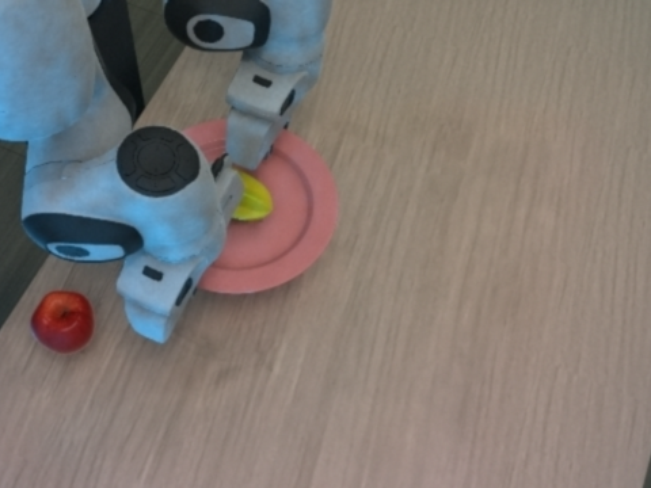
**Question:** how about the red apple at (65, 312), is it farther than 50 centimetres from the camera
True or false?
**Answer:** true

**Question:** how about point (422, 0), is it farther than 200 centimetres from the camera
True or false?
**Answer:** false

**Question:** how about point (118, 235), is it farther than 34 centimetres from the camera
True or false?
**Answer:** true

**Question:** how about point (564, 429), is it farther than 270 centimetres from the camera
True or false?
**Answer:** false

**Question:** how about point (212, 321), is it farther than 74 centimetres from the camera
True or false?
**Answer:** true

**Question:** how about point (632, 224), is it farther than 70 centimetres from the camera
True or false?
**Answer:** true

